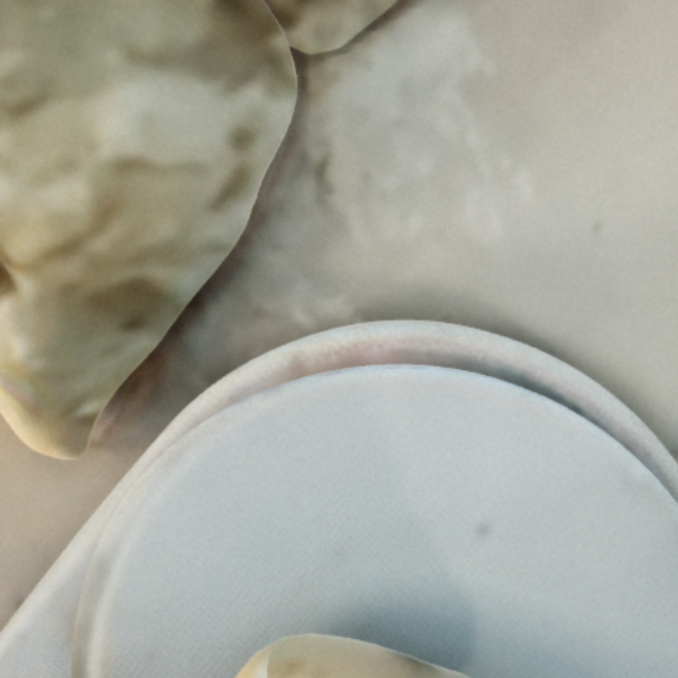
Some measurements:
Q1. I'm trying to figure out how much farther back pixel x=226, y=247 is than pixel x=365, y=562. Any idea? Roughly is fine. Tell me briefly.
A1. The distance from the camera to pixel x=226, y=247 exceeds that to pixel x=365, y=562 by 1 in.

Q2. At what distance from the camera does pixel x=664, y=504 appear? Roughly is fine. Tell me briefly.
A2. From the lens, pixel x=664, y=504 is about 5 in away.

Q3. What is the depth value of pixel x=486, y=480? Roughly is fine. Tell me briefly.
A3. Relative to the camera, pixel x=486, y=480 sits at a depth of 5 in.

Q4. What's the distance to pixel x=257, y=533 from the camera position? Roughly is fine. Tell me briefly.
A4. From where the picture was taken, pixel x=257, y=533 is about 5 in away.

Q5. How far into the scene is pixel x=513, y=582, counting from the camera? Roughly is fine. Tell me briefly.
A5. Pixel x=513, y=582 sits 5 in from the camera.

